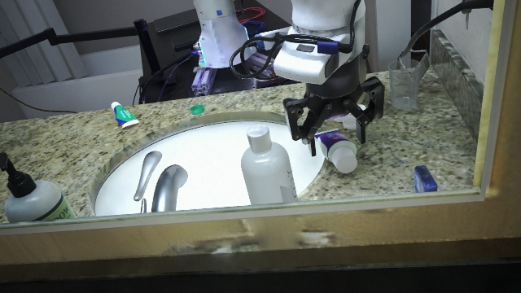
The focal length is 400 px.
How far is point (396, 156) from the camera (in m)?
0.61
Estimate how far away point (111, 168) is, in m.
0.79
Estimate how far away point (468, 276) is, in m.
0.36
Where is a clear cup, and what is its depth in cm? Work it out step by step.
Pixel: (407, 80)
Edges: (404, 59), (404, 109)
Size in the image = 109 - 59 = 50 px
Actual size ≈ 8.9 cm
Depth = focal length · actual size / size in the image = 400 · 8.9 / 50 = 71.2 cm
